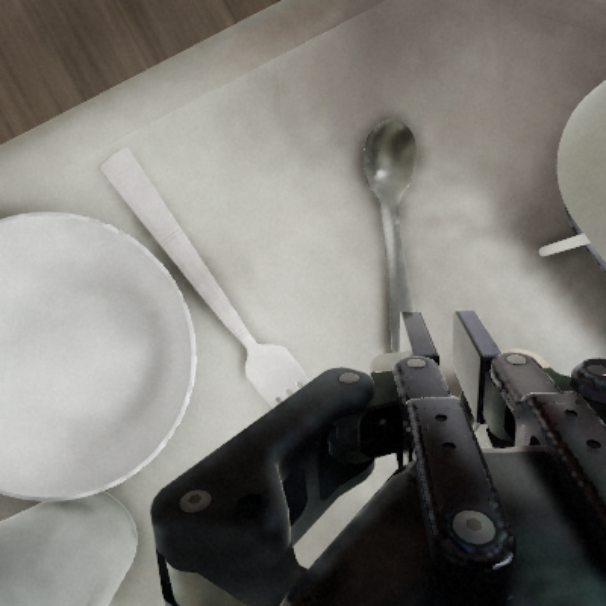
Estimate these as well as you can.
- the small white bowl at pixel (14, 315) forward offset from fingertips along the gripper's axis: 3.3 inches
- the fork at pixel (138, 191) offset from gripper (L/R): Left: 5.6 inches
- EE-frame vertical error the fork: Up: 1.3 inches
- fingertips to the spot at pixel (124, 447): 6.8 inches
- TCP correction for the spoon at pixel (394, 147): Left: 0.2 inches, up: 2.2 inches
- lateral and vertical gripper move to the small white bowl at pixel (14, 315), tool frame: Left: 8.1 inches, down: 1.1 inches
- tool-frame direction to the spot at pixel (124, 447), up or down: Down
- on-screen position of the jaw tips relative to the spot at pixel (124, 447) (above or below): Above
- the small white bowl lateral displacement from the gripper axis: Left: 8.1 inches
